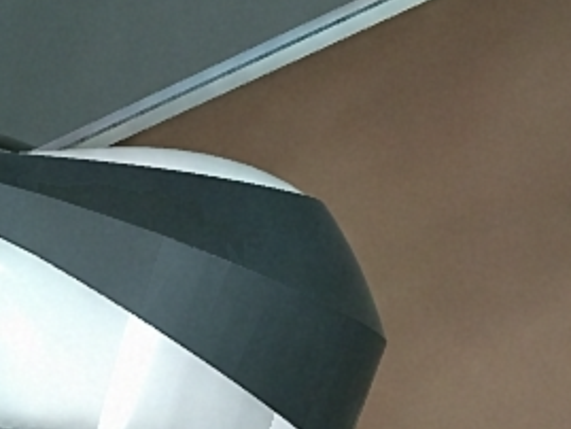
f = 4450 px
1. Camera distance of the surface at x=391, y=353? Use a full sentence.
The surface at x=391, y=353 lies at roughly 1.5 metres from the camera.
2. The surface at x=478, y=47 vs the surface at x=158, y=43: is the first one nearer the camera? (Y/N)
Y
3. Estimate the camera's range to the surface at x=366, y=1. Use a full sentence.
The depth of the surface at x=366, y=1 is 1.6 metres.
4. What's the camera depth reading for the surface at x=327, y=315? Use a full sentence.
The distance between the lens and the surface at x=327, y=315 is 1.0 metres.
